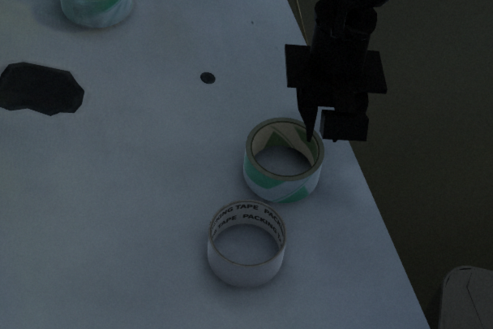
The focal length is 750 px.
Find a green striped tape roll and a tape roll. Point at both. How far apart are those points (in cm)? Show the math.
Green striped tape roll: pixel (276, 132), depth ~ 89.2 cm
Tape roll: pixel (263, 210), depth ~ 81.8 cm
Gap in the image plane ~ 9.1 cm
Depth gap = 89.2 - 81.8 = 7.4 cm
Distance = sqrt(gap in the image plane**2 + depth gap**2) = sqrt(9.1**2 + 7.4**2) = 11.7 cm
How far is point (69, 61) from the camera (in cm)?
95.1
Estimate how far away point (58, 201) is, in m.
0.83
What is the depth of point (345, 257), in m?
0.84
